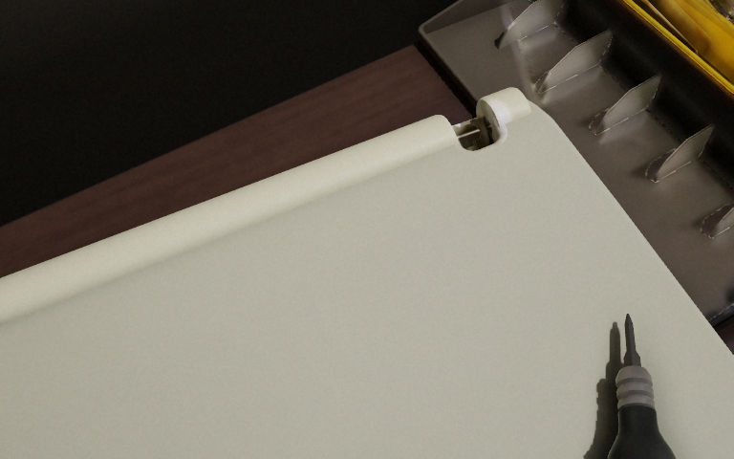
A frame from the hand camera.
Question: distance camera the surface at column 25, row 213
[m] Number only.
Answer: 0.285

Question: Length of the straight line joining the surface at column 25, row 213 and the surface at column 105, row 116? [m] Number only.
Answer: 0.047

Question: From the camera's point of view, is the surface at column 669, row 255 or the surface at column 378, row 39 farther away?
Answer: surface at column 378, row 39

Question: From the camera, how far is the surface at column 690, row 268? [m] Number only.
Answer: 0.247

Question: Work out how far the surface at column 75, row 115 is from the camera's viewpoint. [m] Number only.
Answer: 0.265

